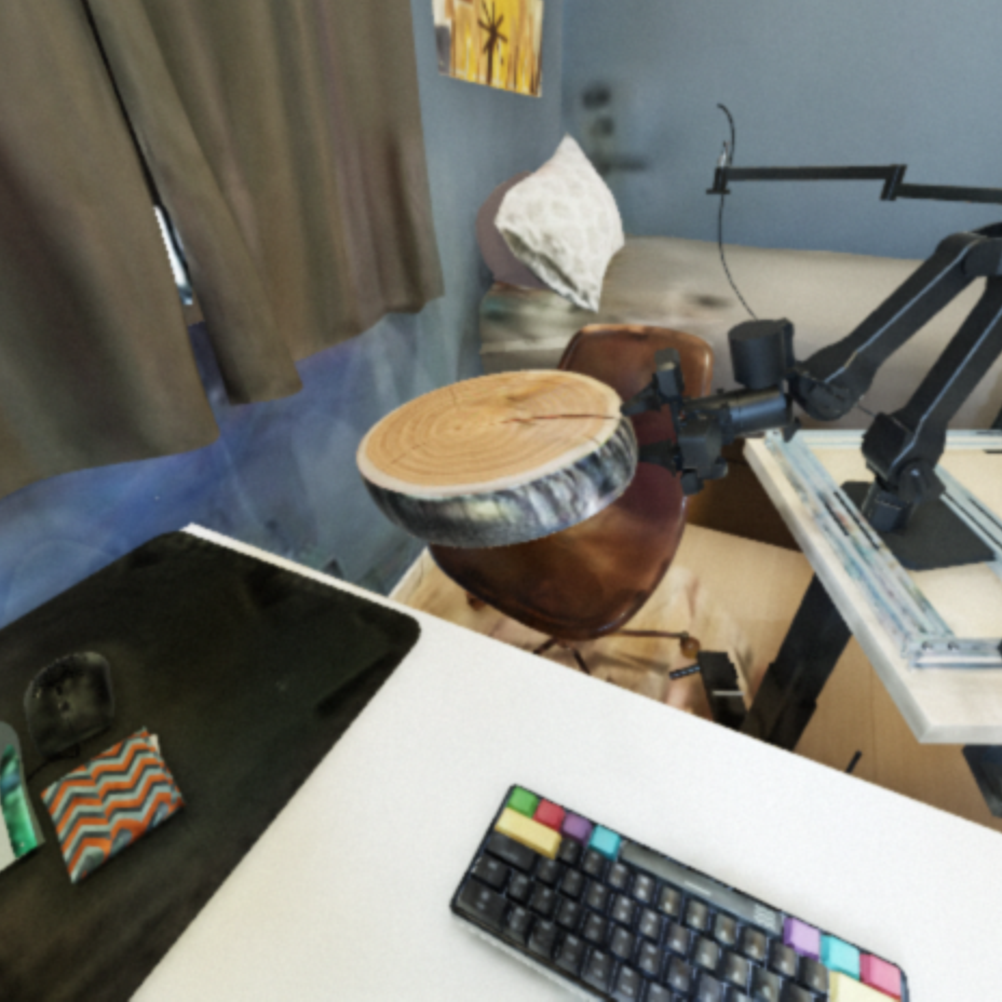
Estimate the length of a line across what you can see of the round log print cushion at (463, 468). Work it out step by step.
Actual size ≈ 32.6 cm
Endpoints: (369, 492), (632, 426)
Size in the image = sqrt((632 - 369)^2 + (492 - 426)^2) = 271 px
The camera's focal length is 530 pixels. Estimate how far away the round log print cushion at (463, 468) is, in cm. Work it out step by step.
Distance = focal length * actual size / size in the image = 530 * 32.6 / 271 = 63.8 cm
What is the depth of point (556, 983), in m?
0.362
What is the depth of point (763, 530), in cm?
187.7
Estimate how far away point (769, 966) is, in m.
0.350
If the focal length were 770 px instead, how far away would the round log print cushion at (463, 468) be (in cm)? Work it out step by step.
Distance = focal length * actual size / size in the image = 770 * 32.6 / 271 = 92.6 cm
